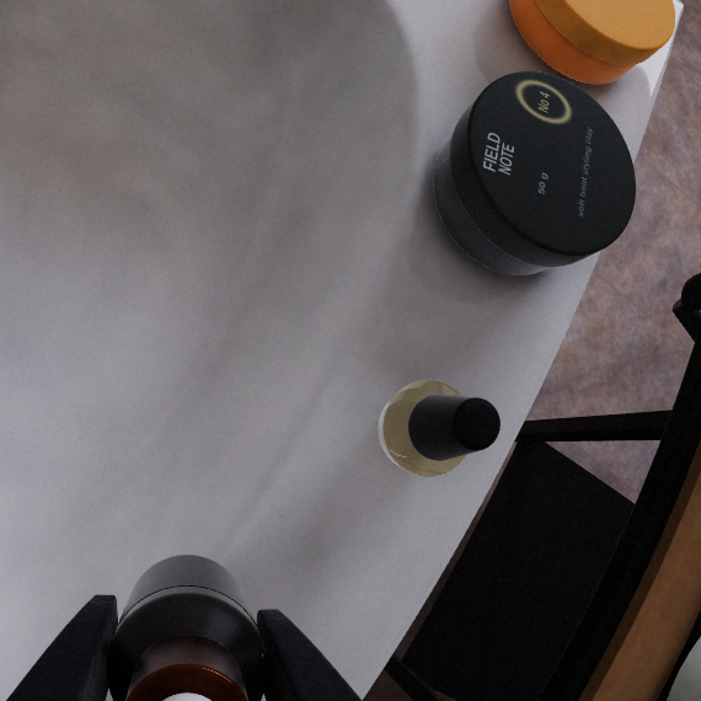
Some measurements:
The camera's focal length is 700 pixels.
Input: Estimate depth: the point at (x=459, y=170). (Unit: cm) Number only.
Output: 24.9
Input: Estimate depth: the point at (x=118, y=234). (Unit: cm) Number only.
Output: 36.9
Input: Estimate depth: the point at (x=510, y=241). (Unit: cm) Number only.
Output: 24.8
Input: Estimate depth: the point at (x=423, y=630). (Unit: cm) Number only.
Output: 96.0
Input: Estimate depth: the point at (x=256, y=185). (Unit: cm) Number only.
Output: 36.1
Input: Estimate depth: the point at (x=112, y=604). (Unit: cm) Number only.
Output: 14.6
